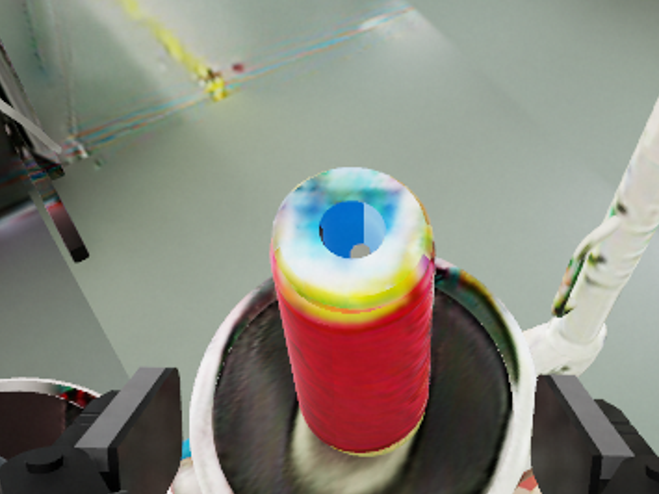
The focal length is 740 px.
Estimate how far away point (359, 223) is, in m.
0.19
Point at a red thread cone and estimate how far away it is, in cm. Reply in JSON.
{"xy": [344, 363], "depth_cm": 19.4}
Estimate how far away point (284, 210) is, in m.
0.18
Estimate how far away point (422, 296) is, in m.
0.18
